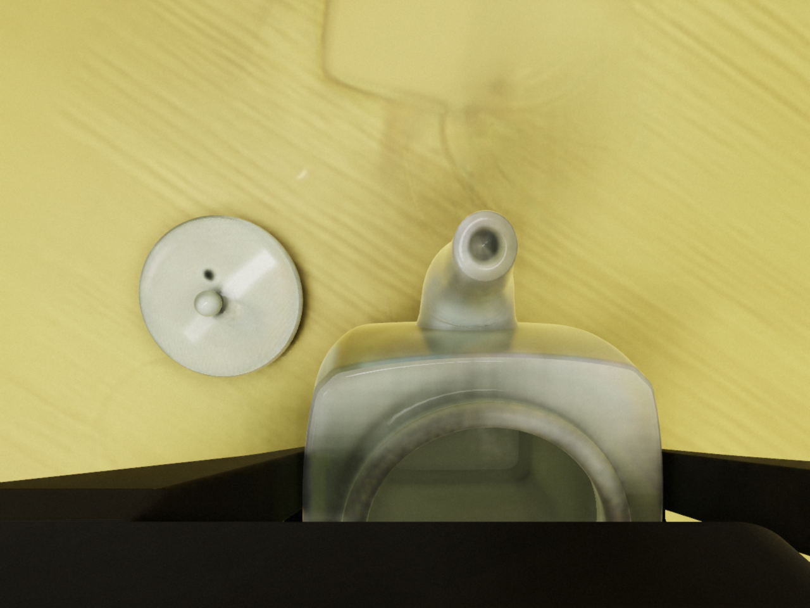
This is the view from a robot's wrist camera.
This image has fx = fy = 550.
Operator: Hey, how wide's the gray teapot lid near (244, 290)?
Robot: 5.5 centimeters
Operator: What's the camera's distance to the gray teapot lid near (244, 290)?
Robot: 17.8 centimeters
